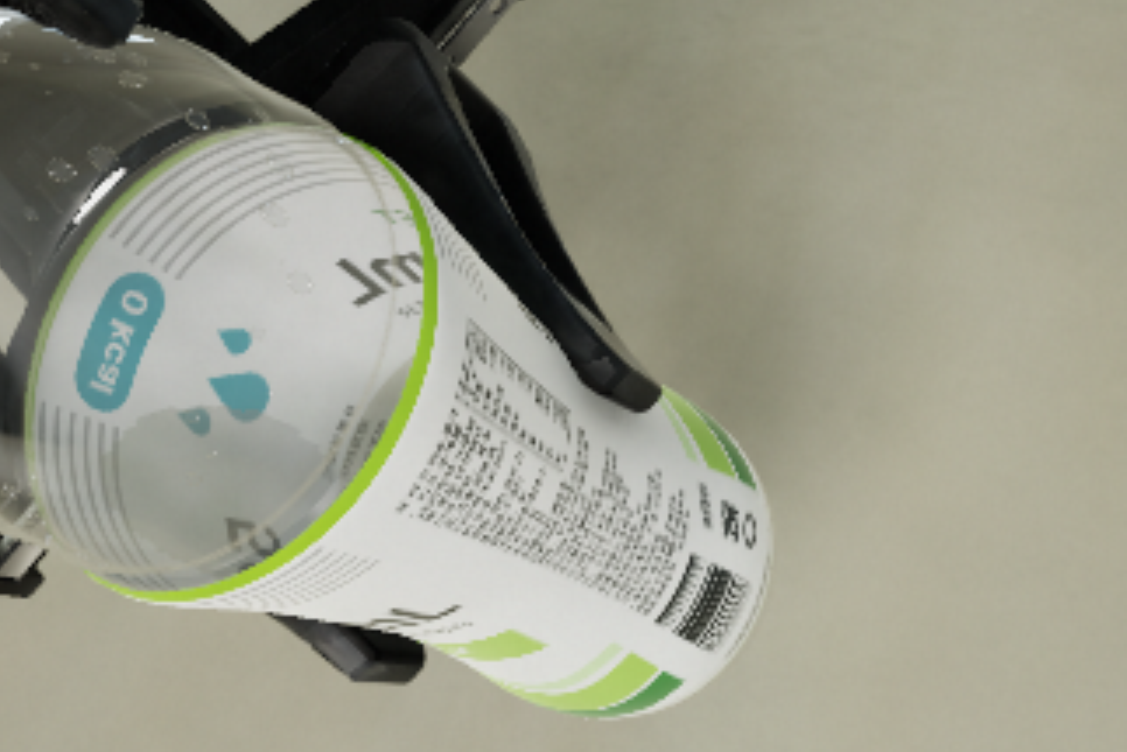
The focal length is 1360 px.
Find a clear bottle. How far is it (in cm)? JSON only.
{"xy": [15, 264], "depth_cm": 13.4}
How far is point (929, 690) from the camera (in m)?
0.36
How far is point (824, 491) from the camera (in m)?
0.41
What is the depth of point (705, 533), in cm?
24.8
